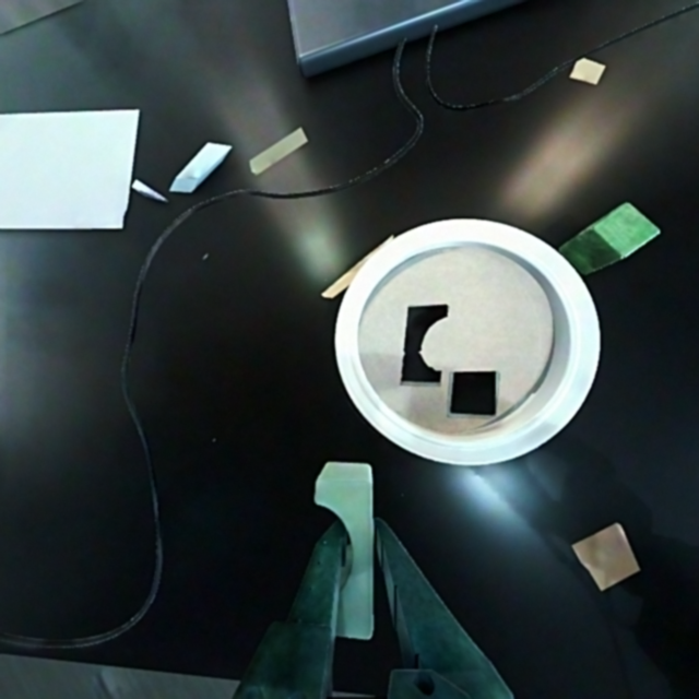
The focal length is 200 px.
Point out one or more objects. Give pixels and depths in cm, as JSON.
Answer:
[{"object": "pale block", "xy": [352, 620], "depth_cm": 8.9}, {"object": "white round container", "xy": [442, 353], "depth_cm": 15.6}, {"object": "green block", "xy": [597, 243], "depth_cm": 14.4}, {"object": "small white slab", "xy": [201, 160], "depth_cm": 21.4}]

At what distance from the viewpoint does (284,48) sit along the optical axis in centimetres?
22.5

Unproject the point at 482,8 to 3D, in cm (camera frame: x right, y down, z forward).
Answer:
(12.3, -31.8, 18.9)

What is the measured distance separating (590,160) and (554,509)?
28.8cm

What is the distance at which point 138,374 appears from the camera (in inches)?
8.56

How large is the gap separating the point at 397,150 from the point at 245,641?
0.474 m

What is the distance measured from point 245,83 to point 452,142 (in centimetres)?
24.3

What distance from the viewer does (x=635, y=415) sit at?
0.153 meters

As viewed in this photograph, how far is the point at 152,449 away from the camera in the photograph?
208 millimetres

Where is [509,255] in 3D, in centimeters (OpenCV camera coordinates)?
(11.7, -6.9, 14.8)

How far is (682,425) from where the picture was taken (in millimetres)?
149

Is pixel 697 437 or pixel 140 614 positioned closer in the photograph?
pixel 697 437

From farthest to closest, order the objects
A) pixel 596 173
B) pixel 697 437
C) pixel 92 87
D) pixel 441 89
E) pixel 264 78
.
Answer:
pixel 92 87, pixel 264 78, pixel 441 89, pixel 596 173, pixel 697 437

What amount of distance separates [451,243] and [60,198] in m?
0.458

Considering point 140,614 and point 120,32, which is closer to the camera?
point 140,614

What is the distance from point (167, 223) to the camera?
22.8 cm

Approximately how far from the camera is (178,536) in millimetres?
196

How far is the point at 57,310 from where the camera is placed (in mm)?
240
